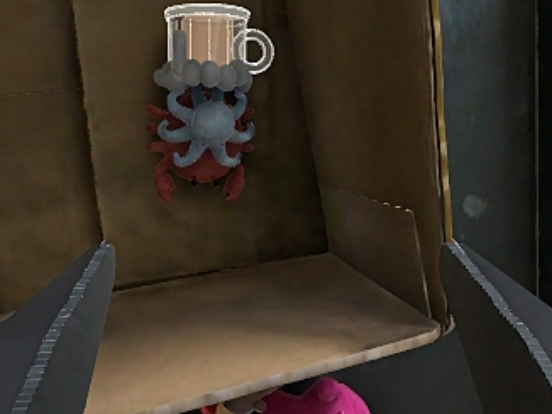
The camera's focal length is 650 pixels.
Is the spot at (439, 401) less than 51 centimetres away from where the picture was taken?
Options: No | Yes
Yes
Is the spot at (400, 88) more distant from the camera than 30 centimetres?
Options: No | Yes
No
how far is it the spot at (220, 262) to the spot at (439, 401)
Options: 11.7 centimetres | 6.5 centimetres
11.7 centimetres
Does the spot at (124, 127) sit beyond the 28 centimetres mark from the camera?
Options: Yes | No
No
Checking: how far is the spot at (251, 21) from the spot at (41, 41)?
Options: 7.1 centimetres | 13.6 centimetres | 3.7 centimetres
7.1 centimetres
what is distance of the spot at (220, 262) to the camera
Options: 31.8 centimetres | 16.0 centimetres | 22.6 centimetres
22.6 centimetres
